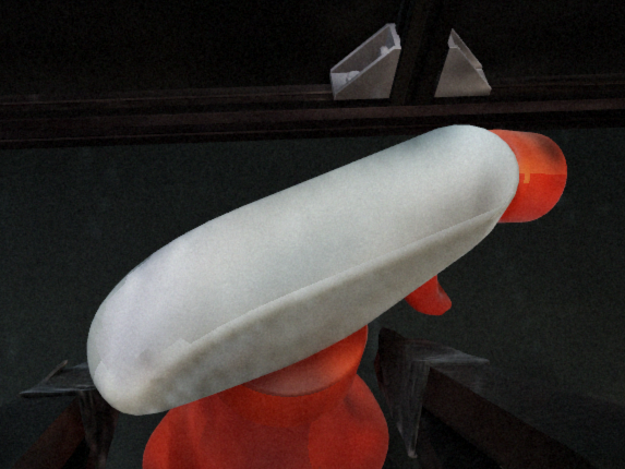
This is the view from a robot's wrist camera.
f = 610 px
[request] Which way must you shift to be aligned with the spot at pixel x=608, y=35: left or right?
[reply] Right.
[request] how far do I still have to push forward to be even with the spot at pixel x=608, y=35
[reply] 20.2 cm.
